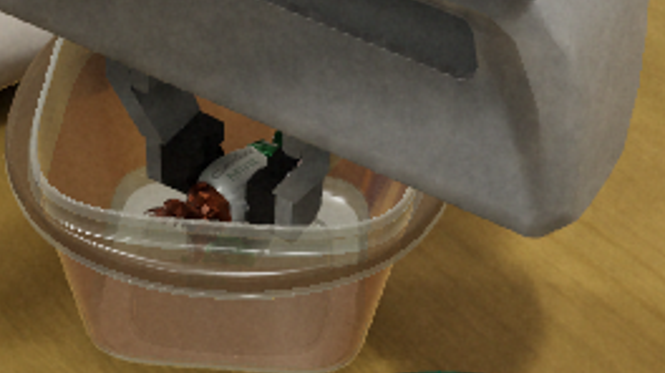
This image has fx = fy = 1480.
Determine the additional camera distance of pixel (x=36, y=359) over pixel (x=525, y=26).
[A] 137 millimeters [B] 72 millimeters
A
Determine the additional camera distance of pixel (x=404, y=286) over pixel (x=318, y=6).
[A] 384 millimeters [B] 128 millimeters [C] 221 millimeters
B
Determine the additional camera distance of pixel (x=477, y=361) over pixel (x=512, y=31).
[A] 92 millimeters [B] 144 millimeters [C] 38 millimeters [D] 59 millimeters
B
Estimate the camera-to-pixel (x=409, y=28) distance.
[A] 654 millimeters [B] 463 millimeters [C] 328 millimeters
C
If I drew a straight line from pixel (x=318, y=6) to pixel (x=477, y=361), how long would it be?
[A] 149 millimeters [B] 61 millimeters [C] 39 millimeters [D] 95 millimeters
A
